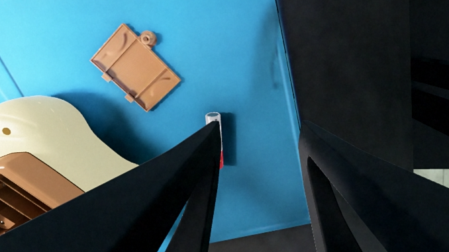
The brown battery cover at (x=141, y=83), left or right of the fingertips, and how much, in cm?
8.0 cm left.

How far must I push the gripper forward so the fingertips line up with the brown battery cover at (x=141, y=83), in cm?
6.3 cm.

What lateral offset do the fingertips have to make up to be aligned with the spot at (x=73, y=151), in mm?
116 mm left.

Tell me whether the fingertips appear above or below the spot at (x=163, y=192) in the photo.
Above.

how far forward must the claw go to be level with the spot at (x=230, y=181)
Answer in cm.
4.7 cm.

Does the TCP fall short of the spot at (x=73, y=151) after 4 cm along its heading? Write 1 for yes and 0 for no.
0

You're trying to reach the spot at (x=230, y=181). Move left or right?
Left.

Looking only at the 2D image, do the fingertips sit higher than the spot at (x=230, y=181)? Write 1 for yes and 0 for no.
1.

